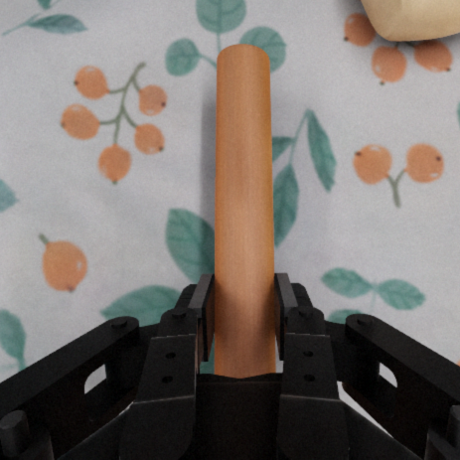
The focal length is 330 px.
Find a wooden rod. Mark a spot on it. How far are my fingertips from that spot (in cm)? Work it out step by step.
Where the fingertips would meet: pixel (244, 298), depth ≈ 15.3 cm
Wooden rod: pixel (236, 81), depth ≈ 15.2 cm
Ahead = object depth - fingertip depth = 15.2 - 15.3 = -0.1 cm
Right of the fingertips ≈ -0.4 cm
Down from the fingertips ≈ -9.9 cm
Straight-line distance = √(ahead² + right² + down²) = √((-0.1)² + (-0.4)² + (-9.9)²) = 9.9 cm
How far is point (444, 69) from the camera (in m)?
0.196
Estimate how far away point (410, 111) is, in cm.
19.3
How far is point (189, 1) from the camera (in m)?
0.199
